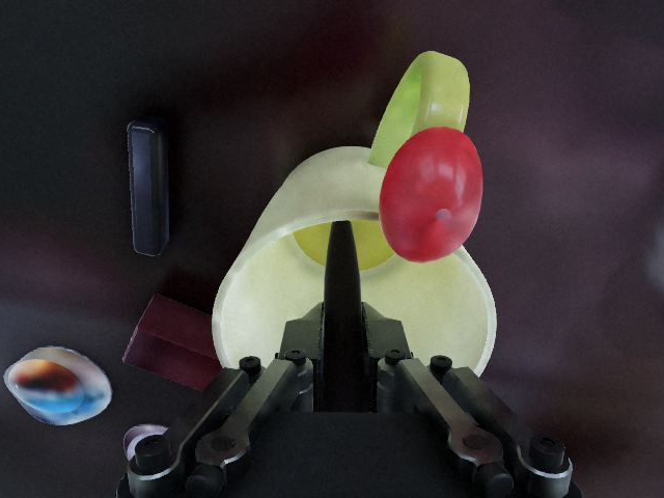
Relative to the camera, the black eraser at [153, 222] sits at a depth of 231 mm.
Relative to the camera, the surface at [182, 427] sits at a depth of 107 mm.
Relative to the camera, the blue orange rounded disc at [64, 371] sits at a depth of 300 mm.
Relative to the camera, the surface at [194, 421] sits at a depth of 110 mm.
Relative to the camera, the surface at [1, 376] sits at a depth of 306 mm.
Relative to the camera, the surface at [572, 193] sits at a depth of 241 mm.
